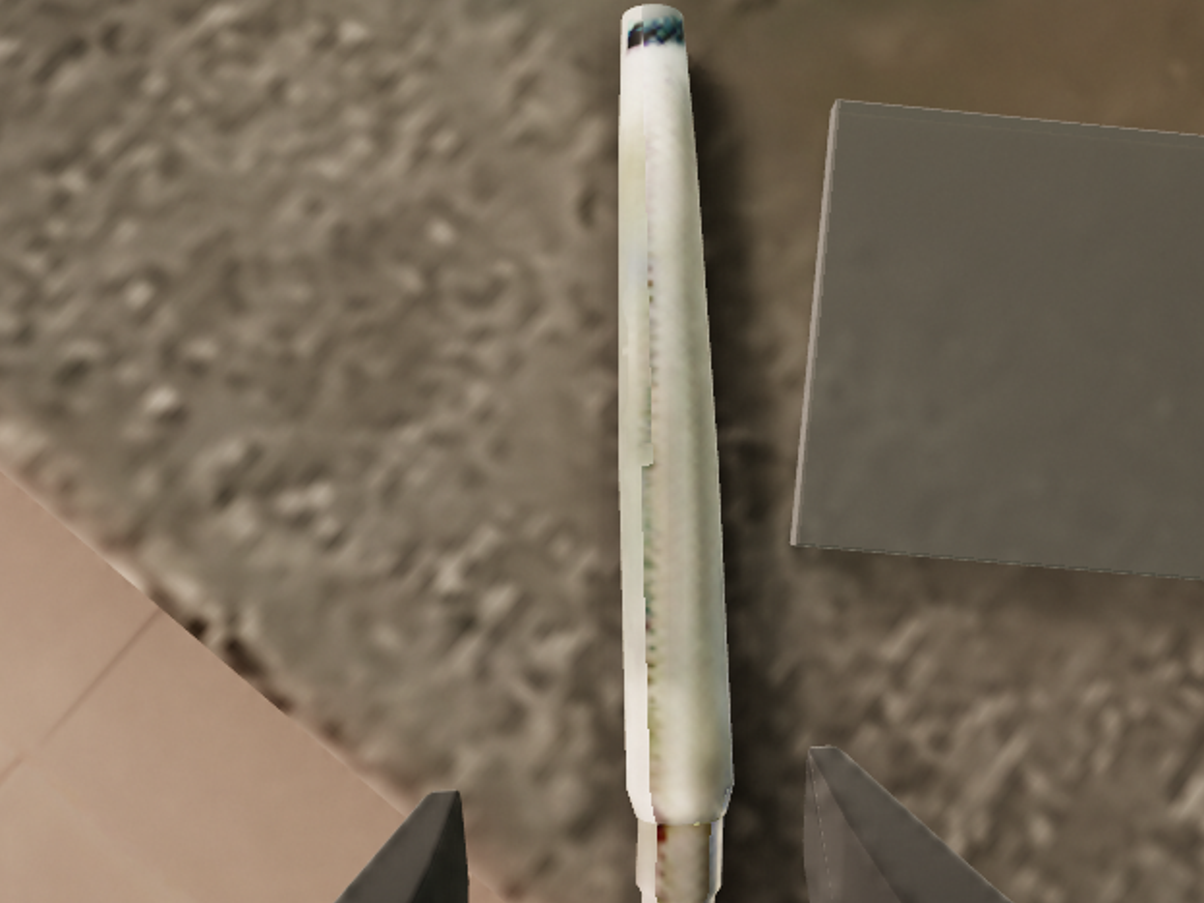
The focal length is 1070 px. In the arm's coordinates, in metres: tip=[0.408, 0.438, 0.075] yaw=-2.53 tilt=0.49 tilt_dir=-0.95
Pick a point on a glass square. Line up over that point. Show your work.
Glass square: pixel (1137, 306)
Spot straight below the gripper: (633, 765)
Error right in the image: about 0.070 m
Error up in the image: about 0.055 m
Image right, in the arm's axes = (cos(yaw), sin(yaw)) = (cos(-2.53), sin(-2.53)) = (-0.819, -0.574)
Image up, in the arm's axes = (-sin(yaw), cos(yaw)) = (0.574, -0.819)
Move = error right * image right + error up * image up = 0.070 * (-0.819, -0.574) + 0.055 * (0.574, -0.819) = (-0.026, -0.085) m
Goal = tip + move = (0.408, 0.438) + (-0.026, -0.085) = (0.382, 0.353) m
Distance to move = sqrt((-0.026)^2 + (-0.085)^2) = 0.089 m
Lined up before moving (within 0.02 m)? 0.089 >= 0.02, so no
